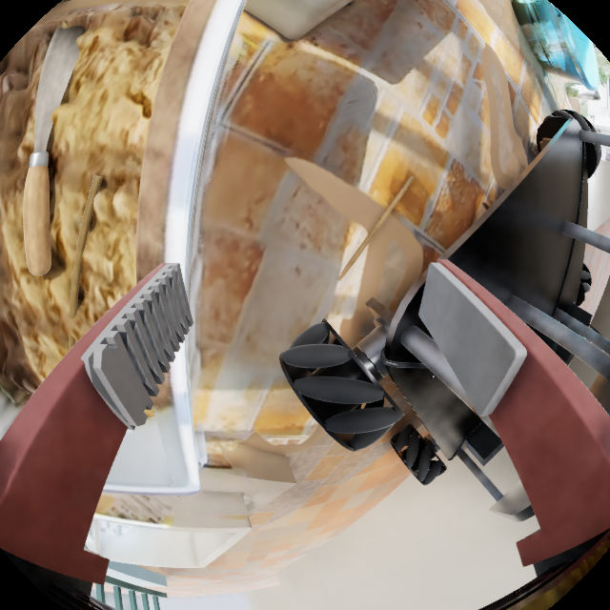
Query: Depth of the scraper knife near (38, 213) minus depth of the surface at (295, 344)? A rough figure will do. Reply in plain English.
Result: Roughly -19 cm.
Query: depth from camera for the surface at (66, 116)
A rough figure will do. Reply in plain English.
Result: Looks like 9 cm.
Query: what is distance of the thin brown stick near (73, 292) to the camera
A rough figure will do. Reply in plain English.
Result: 14 cm or so.
